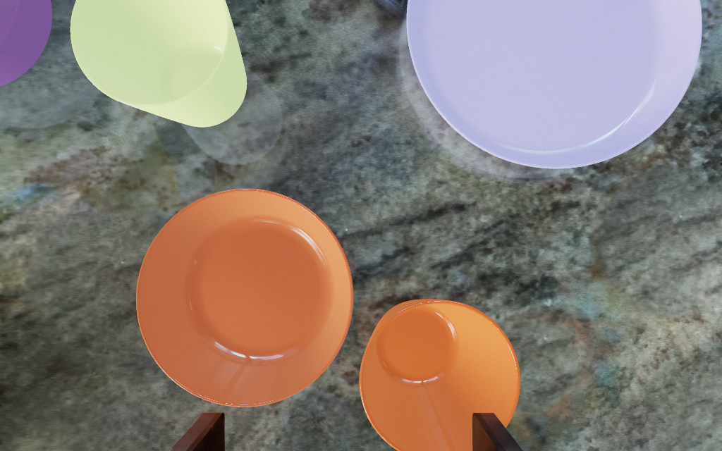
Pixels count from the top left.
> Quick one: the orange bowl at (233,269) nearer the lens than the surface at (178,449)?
No.
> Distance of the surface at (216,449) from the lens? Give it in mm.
152 millimeters.
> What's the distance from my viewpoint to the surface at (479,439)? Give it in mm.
153 millimeters.
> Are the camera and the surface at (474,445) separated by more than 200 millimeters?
No.
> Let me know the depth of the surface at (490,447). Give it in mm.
140 millimeters.
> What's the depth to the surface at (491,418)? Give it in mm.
154 millimeters.
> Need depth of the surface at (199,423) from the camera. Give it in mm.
150 millimeters.
